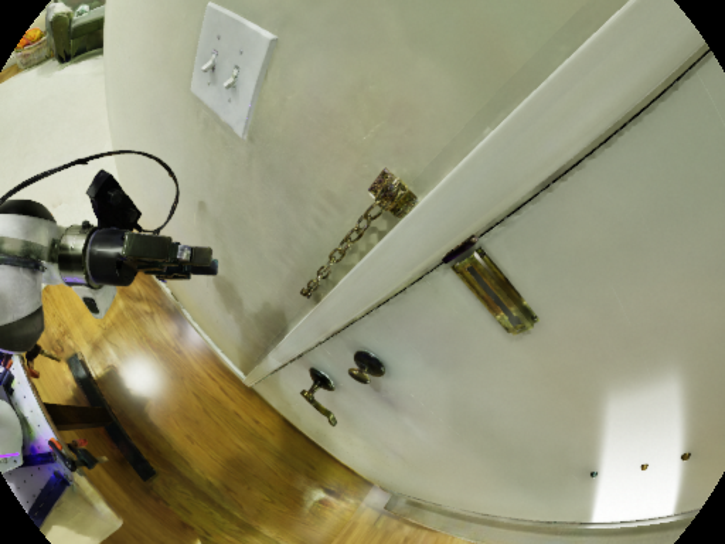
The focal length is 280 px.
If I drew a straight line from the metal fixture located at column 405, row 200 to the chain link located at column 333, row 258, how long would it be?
10.4 centimeters
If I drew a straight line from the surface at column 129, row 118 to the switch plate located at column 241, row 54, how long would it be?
48.7 centimeters
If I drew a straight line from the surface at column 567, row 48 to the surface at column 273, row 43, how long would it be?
22.0 centimeters
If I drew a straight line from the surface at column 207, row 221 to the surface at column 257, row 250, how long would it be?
13.9 centimeters
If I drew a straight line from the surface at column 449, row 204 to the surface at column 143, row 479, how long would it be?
153.3 centimeters
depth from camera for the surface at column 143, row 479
75.8 centimeters
